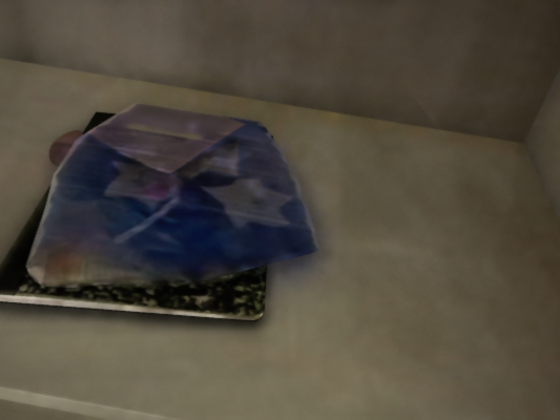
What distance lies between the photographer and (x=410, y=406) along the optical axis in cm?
31.2

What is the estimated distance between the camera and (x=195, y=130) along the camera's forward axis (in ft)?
1.622

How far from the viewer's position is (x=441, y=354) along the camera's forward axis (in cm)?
34.4

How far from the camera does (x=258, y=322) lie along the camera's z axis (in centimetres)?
35.0

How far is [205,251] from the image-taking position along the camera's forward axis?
0.368 m

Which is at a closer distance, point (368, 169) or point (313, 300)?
point (313, 300)

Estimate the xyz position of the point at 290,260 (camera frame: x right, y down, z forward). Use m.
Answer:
(0.008, 0.041, 0.400)

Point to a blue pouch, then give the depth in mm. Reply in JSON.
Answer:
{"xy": [148, 202], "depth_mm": 400}

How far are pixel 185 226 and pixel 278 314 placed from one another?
3.87 inches

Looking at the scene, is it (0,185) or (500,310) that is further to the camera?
(0,185)

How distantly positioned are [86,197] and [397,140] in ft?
1.103

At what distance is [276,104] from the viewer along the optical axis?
0.597 m

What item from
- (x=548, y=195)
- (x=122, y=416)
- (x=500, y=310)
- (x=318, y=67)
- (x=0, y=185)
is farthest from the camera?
(x=318, y=67)

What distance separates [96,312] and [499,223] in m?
0.356

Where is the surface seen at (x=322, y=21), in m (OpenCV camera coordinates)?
(0.045, -0.201, 0.533)

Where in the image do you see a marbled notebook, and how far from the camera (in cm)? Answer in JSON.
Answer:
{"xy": [161, 299], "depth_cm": 34.4}

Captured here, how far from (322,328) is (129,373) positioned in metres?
0.130

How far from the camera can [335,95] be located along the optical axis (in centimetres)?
58.3

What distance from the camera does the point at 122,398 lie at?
299 mm
